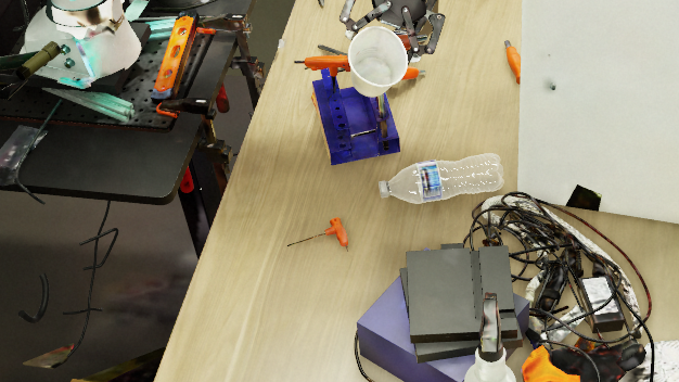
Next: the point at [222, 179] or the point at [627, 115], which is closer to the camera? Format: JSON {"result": "point at [627, 115]"}
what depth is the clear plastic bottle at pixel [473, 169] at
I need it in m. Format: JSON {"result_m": 1.84}
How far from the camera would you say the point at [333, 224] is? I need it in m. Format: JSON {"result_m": 1.86}
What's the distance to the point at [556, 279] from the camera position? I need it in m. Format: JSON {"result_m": 1.72}
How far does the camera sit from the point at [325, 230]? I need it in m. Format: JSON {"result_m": 1.85}
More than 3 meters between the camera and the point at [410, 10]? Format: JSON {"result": false}
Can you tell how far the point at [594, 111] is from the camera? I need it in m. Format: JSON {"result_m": 1.69}
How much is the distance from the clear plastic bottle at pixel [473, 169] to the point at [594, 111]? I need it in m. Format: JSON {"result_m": 0.24}
